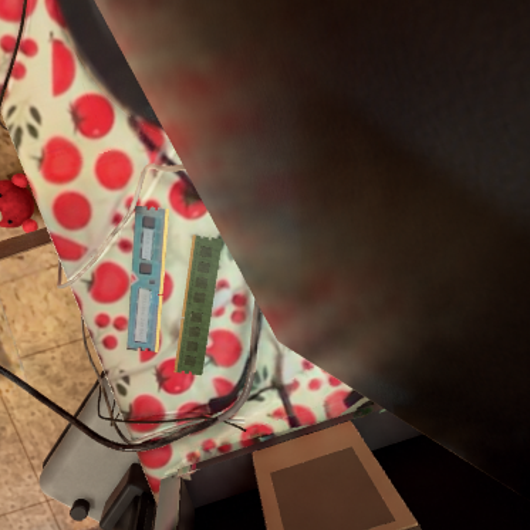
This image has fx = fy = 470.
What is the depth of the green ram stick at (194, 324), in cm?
44.6
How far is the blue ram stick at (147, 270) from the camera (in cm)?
43.4
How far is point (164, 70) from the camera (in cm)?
17.0
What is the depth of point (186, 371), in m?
0.448
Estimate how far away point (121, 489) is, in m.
1.010
